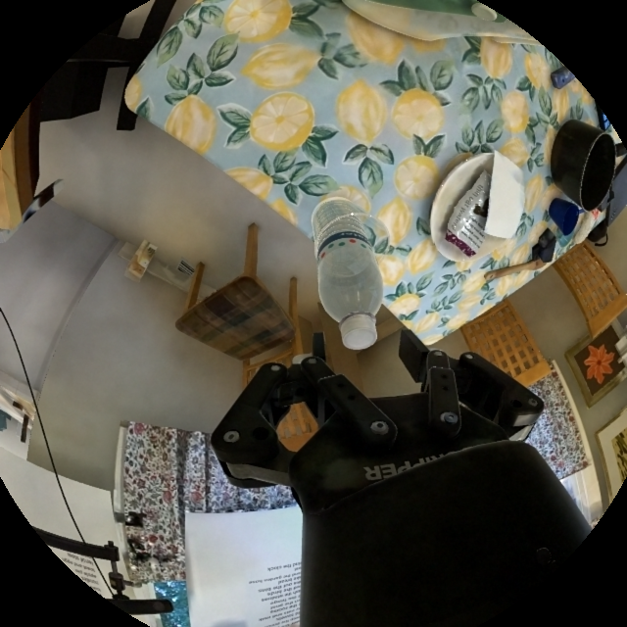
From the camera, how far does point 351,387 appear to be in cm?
9.3

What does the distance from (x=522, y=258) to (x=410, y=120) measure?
472 millimetres

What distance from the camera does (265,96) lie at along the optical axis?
19.9 centimetres

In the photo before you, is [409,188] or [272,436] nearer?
[272,436]

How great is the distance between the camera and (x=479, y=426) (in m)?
0.070

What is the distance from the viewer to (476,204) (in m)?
0.293

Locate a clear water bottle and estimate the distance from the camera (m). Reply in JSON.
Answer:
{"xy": [346, 277], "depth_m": 0.203}

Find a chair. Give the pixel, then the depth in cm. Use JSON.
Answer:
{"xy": [244, 332], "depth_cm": 99.5}

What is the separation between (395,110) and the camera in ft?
0.729

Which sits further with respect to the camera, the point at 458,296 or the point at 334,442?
the point at 458,296

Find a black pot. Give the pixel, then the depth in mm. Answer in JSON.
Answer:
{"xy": [553, 176], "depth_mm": 262}

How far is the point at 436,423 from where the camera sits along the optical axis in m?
0.070

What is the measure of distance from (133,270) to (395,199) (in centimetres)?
112.5

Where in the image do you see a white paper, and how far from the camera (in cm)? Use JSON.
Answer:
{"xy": [506, 207], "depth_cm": 27.7}

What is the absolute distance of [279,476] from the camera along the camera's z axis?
69mm

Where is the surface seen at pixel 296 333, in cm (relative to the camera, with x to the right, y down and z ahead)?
(-8.0, 9.4, 113.0)

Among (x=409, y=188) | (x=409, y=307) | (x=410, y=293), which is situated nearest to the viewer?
(x=409, y=188)

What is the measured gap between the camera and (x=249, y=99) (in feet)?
0.652

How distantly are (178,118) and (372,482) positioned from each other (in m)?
0.366

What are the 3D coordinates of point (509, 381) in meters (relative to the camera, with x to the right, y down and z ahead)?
(0.095, 0.033, 0.088)

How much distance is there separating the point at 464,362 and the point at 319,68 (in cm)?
32.3
